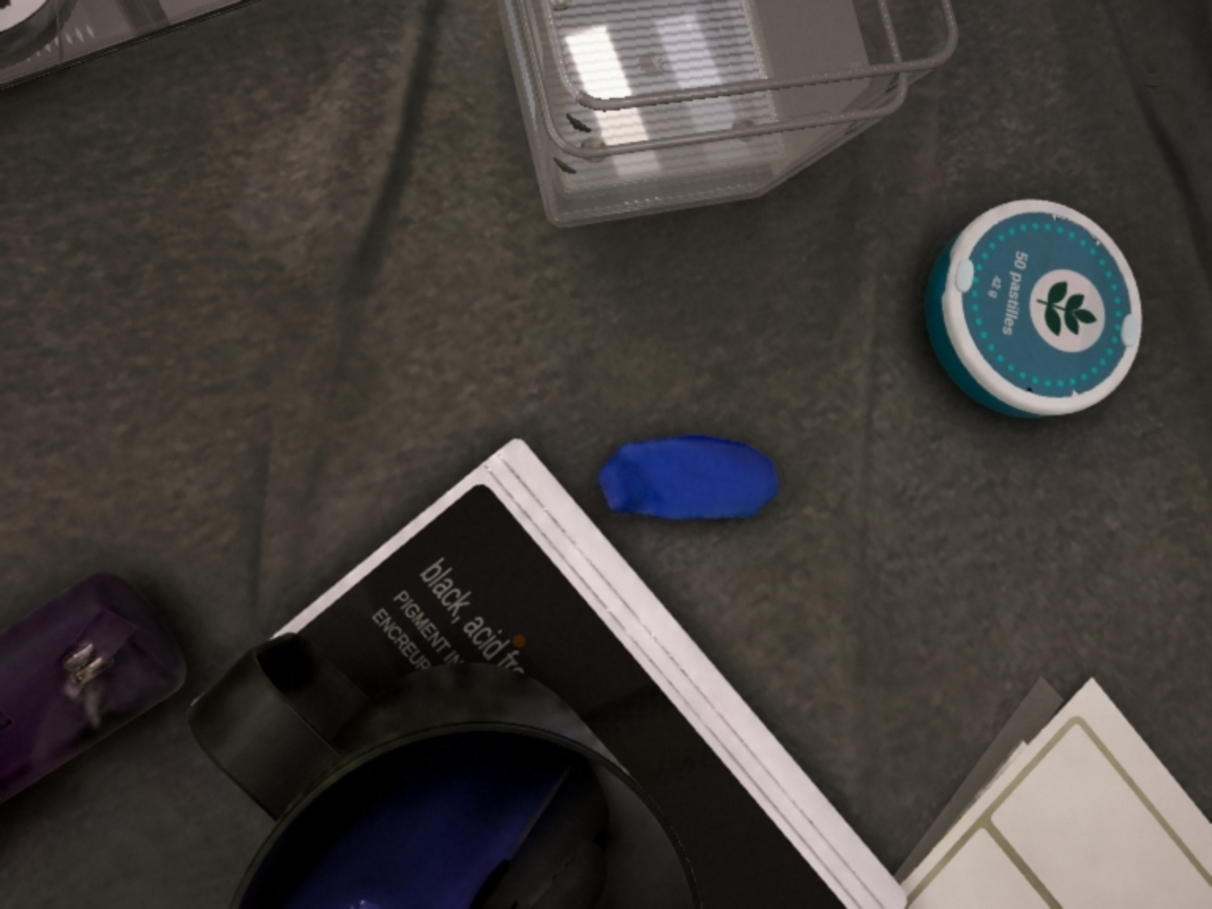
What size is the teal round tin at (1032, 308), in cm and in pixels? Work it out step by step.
Real span ≈ 7.8 cm
Opposite edges: (1032, 200), (1032, 418)
Apparent span = 418 - 200 = 218 px
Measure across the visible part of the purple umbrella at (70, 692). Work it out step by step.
Real span ≈ 3.8 cm
Opposite edges: (22, 617), (100, 739)
Apparent span = sqrt((100 - 22)^2 + (739 - 617)^2) = 145 px
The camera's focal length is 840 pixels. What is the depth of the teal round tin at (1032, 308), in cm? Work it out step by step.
Distance from the camera = focal length * real span / apparent span = 840 * 7.8 / 218 = 30.1 cm
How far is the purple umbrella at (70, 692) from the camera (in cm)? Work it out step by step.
Distance from the camera = focal length * real span / apparent span = 840 * 3.8 / 145 = 22.0 cm
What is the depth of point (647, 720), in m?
0.253
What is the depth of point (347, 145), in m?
0.271
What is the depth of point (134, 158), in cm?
26.3
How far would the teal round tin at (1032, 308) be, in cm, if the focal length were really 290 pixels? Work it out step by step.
Distance from the camera = focal length * real span / apparent span = 290 * 7.8 / 218 = 10.4 cm
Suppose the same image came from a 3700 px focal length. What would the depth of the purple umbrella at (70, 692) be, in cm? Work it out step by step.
Distance from the camera = focal length * real span / apparent span = 3700 * 3.8 / 145 = 97.0 cm
